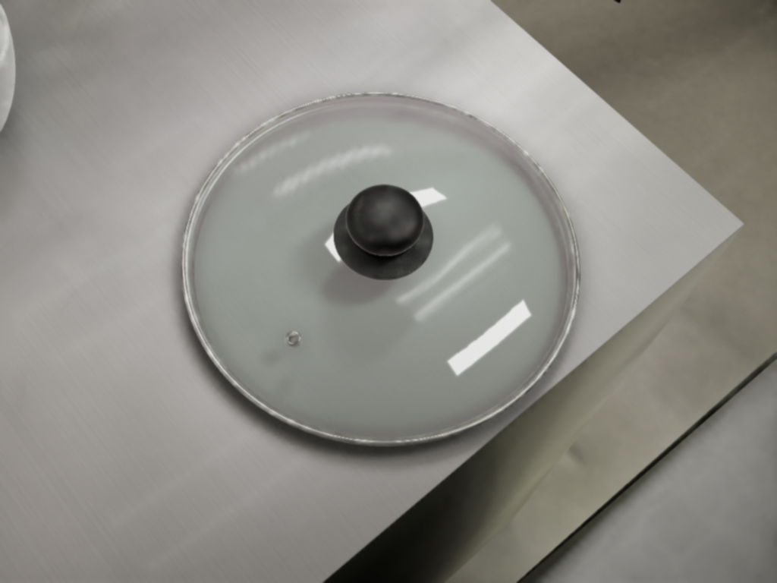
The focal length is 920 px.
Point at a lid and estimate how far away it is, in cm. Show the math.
Location: (371, 250)
Endpoints: (180, 269), (580, 269)
Apparent span = 580 - 180 = 400 px
Physical span ≈ 24.6 cm
Distance = focal length · physical span / apparent span = 920 · 24.6 / 400 = 56.6 cm
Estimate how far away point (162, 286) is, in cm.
56.4
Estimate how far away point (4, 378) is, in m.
0.533
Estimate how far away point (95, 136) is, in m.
0.611
